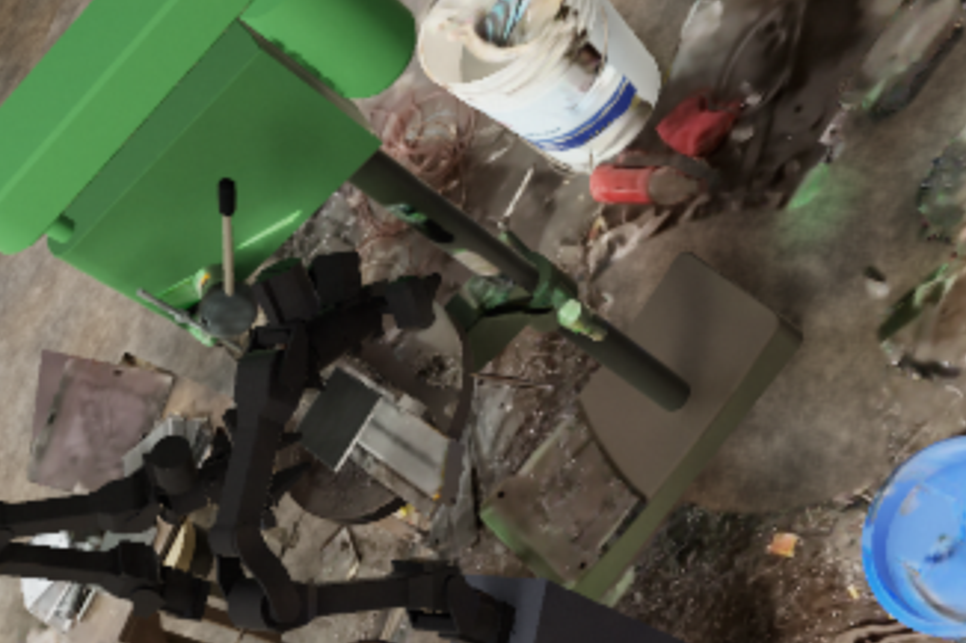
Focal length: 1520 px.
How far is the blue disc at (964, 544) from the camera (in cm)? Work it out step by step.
True size ≈ 29.6 cm
Opposite edges: (964, 435), (964, 636)
Apparent size = 636 − 435 = 201 px
Distance = focal length × true size / apparent size = 1520 × 29.6 / 201 = 223.8 cm
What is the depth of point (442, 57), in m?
2.963
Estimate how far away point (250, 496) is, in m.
1.642
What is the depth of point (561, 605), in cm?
192.9
